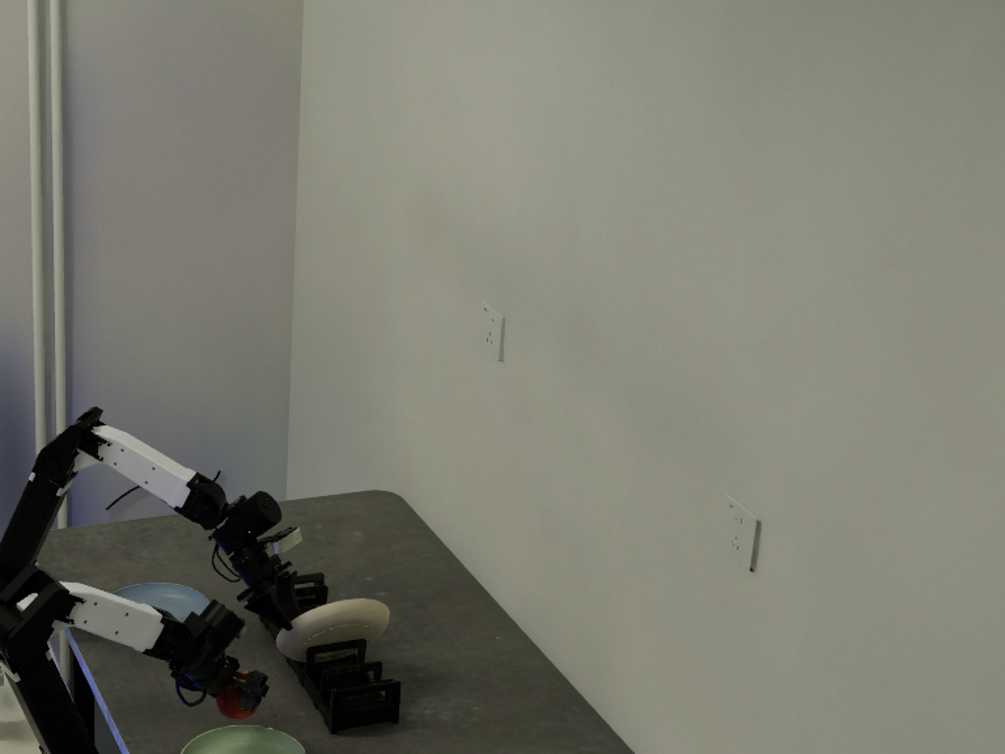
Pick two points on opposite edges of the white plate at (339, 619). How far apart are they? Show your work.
Real size ~ 19.5 cm
Edge pixels: (276, 643), (389, 614)
Size in pixels = sqrt((389 - 276)**2 + (643 - 614)**2) = 117 px
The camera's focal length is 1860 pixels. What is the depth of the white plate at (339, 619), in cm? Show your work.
Depth = focal length * real size / size in pixels = 1860 * 19.5 / 117 = 310.0 cm
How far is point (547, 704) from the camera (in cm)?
313.9
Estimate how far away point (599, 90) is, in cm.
292.8
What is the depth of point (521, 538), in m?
3.351
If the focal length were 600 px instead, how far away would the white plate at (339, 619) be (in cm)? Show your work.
Depth = focal length * real size / size in pixels = 600 * 19.5 / 117 = 100.0 cm
